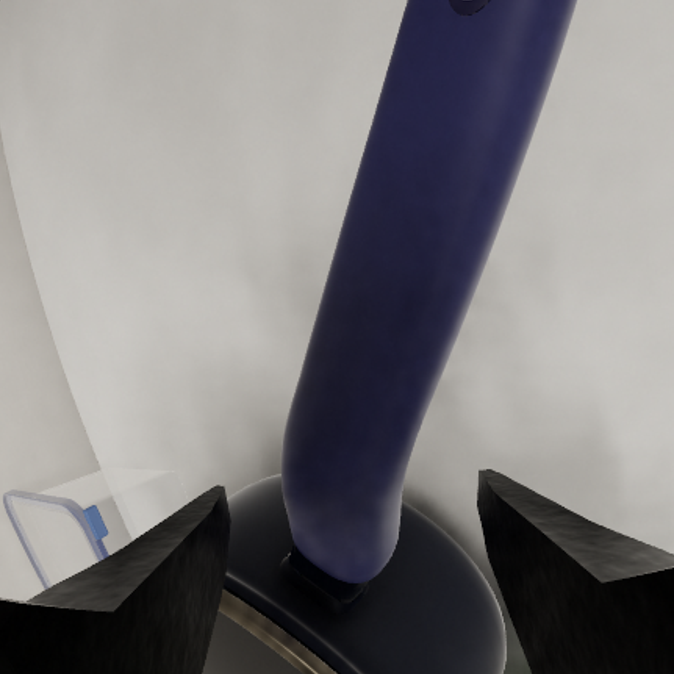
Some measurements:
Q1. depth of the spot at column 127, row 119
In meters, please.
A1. Around 0.234m.

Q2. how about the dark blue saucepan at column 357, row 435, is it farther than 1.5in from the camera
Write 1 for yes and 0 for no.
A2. 1

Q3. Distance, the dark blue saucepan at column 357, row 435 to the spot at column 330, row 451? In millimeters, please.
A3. Around 7mm.

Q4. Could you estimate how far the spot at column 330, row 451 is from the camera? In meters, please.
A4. Around 0.090m.

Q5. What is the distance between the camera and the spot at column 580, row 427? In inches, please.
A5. Around 6.3in.

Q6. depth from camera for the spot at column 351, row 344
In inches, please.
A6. Around 3.2in.

